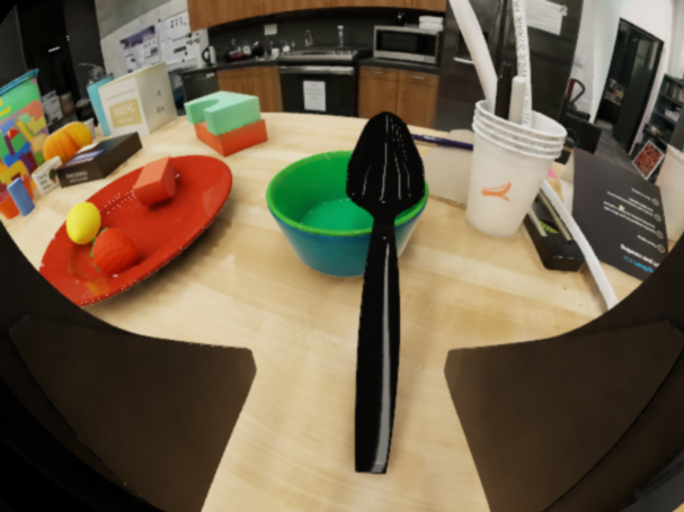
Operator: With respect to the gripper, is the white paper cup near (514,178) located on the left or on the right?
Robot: Pretty sure it's right.
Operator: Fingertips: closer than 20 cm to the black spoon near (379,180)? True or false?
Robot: True.
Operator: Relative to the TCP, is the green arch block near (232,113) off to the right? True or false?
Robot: False.
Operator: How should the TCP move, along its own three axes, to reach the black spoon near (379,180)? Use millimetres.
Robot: In the tool frame, the offset from the fingertips to the black spoon near (379,180) is 18 mm to the right, 45 mm up and 132 mm forward.
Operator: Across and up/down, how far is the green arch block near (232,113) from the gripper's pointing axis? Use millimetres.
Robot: The in-plane displacement from the gripper axis to the green arch block near (232,113) amounts to 172 mm to the left and 120 mm up.
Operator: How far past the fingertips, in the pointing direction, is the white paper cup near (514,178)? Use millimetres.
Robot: 136 mm forward.
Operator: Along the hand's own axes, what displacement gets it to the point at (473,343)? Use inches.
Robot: In the gripper frame, the offset from the fingertips to the point at (473,343) is 3.1 in to the right, 1.8 in down and 2.4 in forward.
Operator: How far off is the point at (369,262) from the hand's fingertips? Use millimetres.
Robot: Estimated at 64 mm.
